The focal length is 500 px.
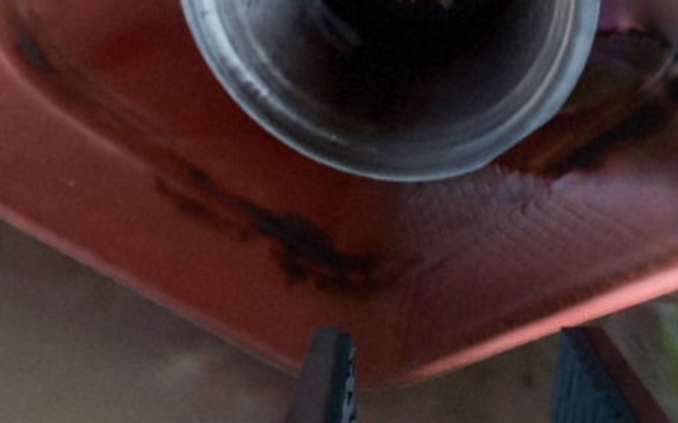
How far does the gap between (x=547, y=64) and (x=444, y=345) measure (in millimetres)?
113

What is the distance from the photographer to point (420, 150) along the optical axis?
9.16 inches

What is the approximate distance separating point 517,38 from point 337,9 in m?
0.100

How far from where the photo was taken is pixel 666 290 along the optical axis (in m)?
0.127

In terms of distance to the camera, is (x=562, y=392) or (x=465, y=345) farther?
(x=465, y=345)

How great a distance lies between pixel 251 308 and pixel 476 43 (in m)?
0.174

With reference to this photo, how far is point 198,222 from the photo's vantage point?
224 mm

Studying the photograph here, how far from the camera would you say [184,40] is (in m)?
0.253

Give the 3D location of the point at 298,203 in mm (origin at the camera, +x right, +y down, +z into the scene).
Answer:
(-19, -4, 248)

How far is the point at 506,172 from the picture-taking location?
0.195m

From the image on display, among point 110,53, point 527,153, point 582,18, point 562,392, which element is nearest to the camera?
point 562,392

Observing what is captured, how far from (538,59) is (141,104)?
0.169m

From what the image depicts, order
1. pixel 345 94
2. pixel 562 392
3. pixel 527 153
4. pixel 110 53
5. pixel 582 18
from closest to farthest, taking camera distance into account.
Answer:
1. pixel 562 392
2. pixel 582 18
3. pixel 527 153
4. pixel 110 53
5. pixel 345 94

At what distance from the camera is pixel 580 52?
165 mm

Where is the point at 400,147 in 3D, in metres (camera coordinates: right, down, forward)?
(0.030, -0.030, 0.237)

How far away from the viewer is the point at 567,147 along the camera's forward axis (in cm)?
17.1

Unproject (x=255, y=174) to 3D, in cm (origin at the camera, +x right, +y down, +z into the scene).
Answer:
(-3.8, -1.8, 24.4)

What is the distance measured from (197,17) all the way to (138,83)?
0.047 m

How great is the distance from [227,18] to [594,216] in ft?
0.539

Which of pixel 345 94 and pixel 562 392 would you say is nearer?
pixel 562 392

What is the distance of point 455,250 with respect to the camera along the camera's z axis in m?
0.208

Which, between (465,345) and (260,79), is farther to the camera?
(260,79)

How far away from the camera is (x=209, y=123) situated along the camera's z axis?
0.794 ft
